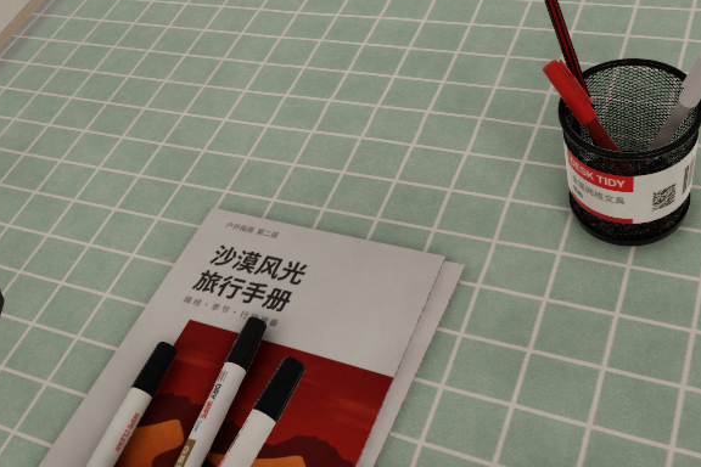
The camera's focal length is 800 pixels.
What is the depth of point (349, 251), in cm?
59.6
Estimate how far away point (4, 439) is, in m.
0.561
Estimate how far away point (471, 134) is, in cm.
65.1
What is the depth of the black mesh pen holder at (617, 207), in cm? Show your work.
Real span ≈ 12.6 cm
Opposite edges: (609, 243), (639, 58)
Span in the image = sqrt((639 - 609)^2 + (243 - 58)^2) = 187 px
Depth = focal length * real span / span in the image = 800 * 12.6 / 187 = 53.9 cm
